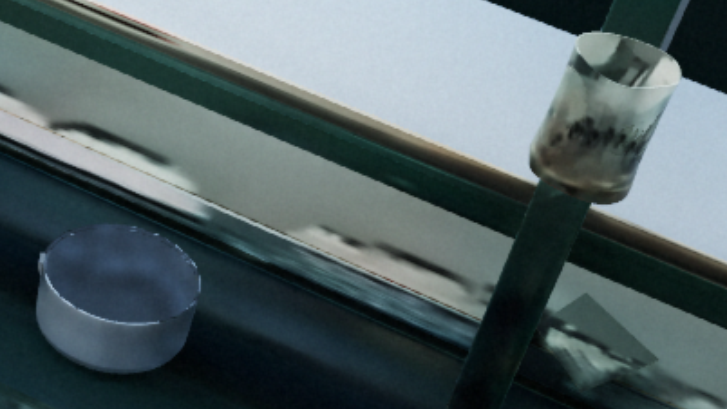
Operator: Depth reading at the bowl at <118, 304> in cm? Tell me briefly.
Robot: The depth at the bowl at <118, 304> is 151 centimetres.
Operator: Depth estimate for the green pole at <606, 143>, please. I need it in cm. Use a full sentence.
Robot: The distance from the camera to the green pole at <606, 143> is 92 centimetres.
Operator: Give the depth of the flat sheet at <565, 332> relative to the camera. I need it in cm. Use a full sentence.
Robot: The distance from the camera to the flat sheet at <565, 332> comes out to 169 centimetres.
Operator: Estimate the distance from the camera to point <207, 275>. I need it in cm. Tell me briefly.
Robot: Point <207, 275> appears at a camera distance of 160 centimetres.
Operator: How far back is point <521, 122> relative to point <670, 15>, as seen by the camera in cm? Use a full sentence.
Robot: The depth offset of point <521, 122> relative to point <670, 15> is 23 centimetres.
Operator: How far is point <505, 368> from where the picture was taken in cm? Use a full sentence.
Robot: In this image, the depth of point <505, 368> is roughly 111 centimetres.
